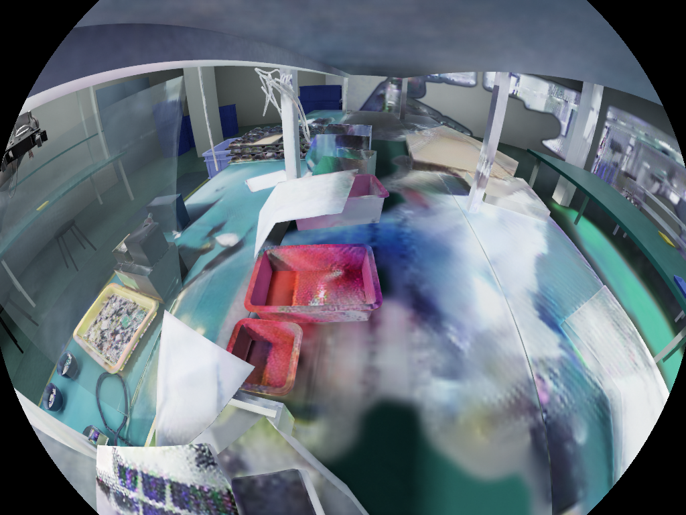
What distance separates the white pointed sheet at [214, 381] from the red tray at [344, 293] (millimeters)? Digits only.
310

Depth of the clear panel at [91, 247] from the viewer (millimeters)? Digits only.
152

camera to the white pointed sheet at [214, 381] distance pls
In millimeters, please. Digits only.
162

